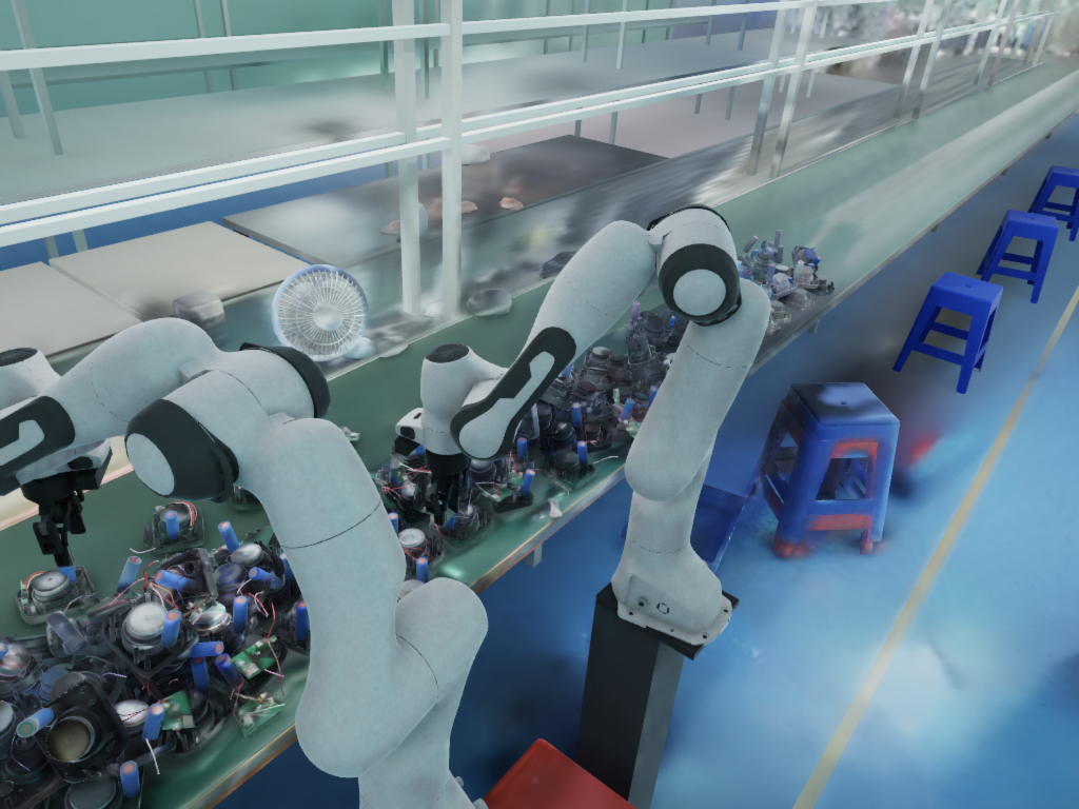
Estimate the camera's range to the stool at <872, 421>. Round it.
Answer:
Around 2.5 meters
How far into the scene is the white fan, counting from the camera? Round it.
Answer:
Around 2.1 meters
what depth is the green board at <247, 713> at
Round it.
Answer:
Around 1.2 meters
